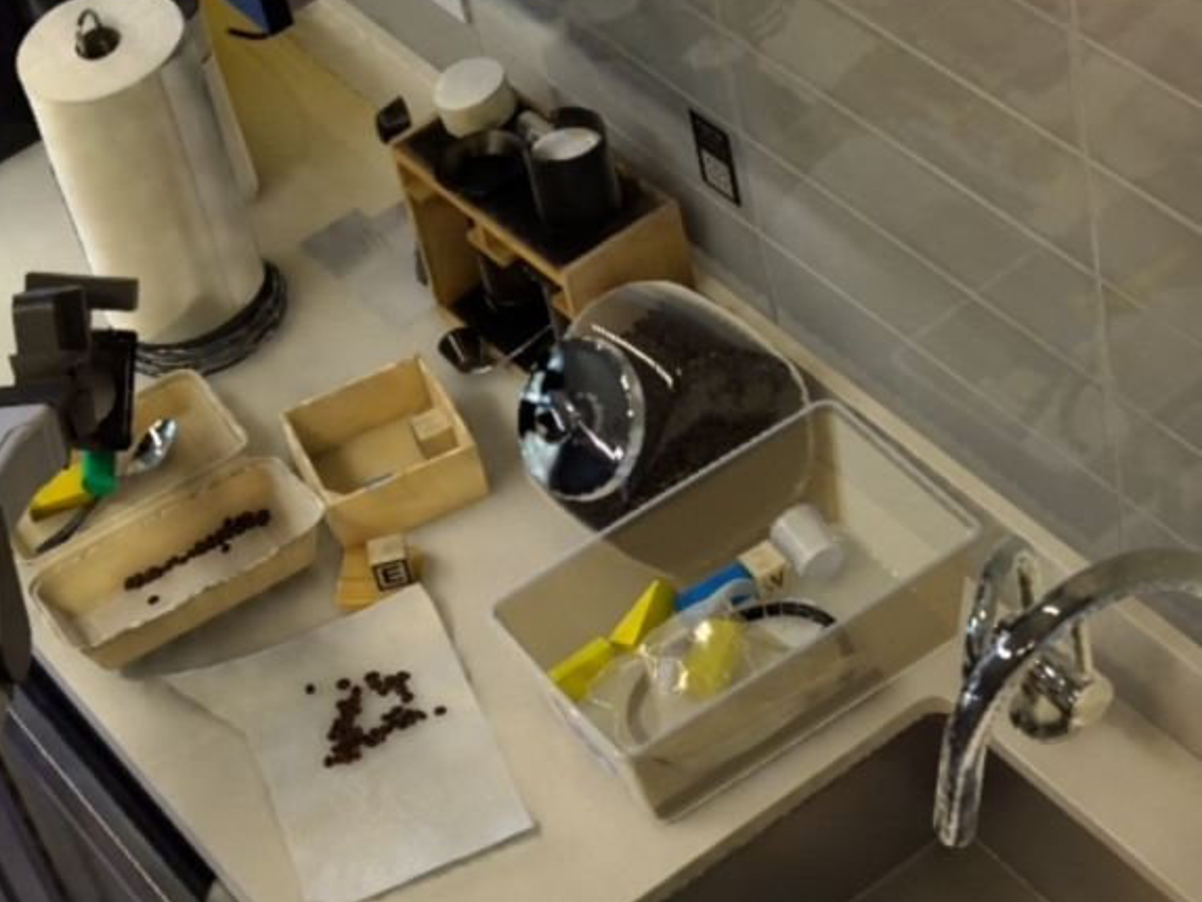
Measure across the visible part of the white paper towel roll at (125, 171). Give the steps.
Actual span ~ 14.6 cm
Edge pixels: (63, 194), (222, 136)
Span in the image = sqrt((222 - 63)**2 + (194 - 136)**2) = 169 px
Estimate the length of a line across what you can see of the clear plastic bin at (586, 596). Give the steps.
Actual span ~ 33.9 cm
Edge pixels: (564, 721), (935, 485)
Span in the image = sqrt((935 - 564)**2 + (721 - 485)**2) = 440 px
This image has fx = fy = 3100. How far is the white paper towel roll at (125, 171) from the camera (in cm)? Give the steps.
Depth = focal length * actual span / span in the image = 3100 * 14.6 / 169 = 267.8 cm
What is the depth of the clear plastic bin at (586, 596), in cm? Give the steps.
Depth = focal length * actual span / span in the image = 3100 * 33.9 / 440 = 238.8 cm
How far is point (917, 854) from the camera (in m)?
2.409
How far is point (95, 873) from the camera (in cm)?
275.9
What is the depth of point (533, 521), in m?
2.539
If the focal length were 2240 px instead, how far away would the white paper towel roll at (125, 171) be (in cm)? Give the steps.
Depth = focal length * actual span / span in the image = 2240 * 14.6 / 169 = 193.5 cm
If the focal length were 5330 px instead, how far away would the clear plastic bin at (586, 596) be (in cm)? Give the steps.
Depth = focal length * actual span / span in the image = 5330 * 33.9 / 440 = 410.7 cm
